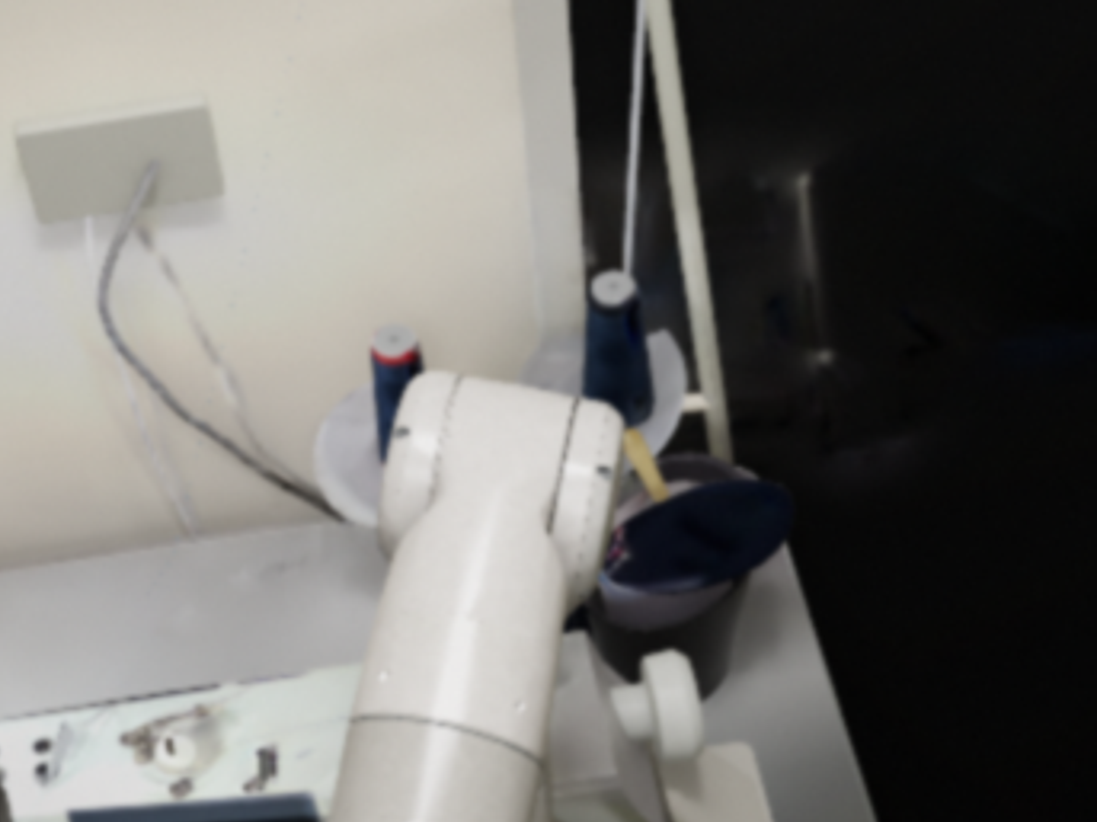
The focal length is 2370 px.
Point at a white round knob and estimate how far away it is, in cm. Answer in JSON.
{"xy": [663, 711], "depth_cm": 148.3}
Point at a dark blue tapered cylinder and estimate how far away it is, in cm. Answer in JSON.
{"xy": [631, 379], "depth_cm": 170.0}
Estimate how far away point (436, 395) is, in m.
1.154
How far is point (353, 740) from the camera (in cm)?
108.7
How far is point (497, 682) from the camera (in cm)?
107.6
